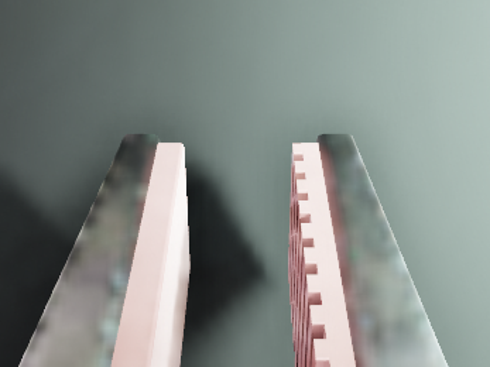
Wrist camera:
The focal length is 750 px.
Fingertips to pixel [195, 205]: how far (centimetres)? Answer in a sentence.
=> The gap is 1.9 centimeters.
